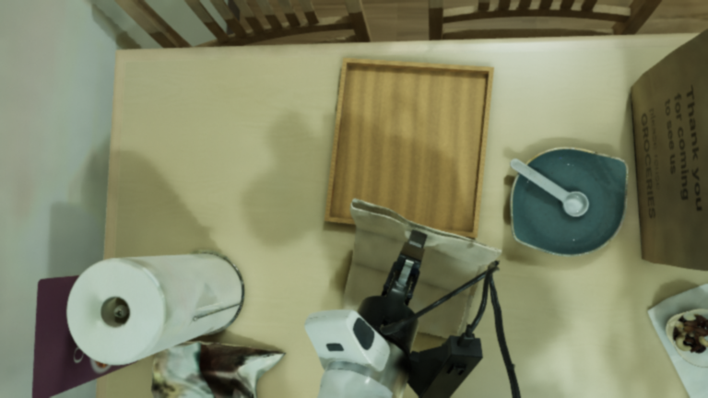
(1) Determine whether the white paper towel roll at (90, 307) is positioned farther from the camera than the wooden tray at (343, 72).
Solution: no
(2) Tell me the distance from the viewpoint to the spot at pixel (247, 79). I need it in cm.
Solution: approximately 102.7 cm
(3) Distance from camera: which is greater, the wooden chair at (239, 38) or the grey measuring spoon at (571, 204)?
Solution: the wooden chair
(4) For this image, determine the depth of the spot at pixel (17, 13). I need it in cm.
Solution: approximately 89.3 cm
(5) camera to the spot at pixel (464, 60) distance pls
I need it in cm.
Solution: approximately 96.8 cm
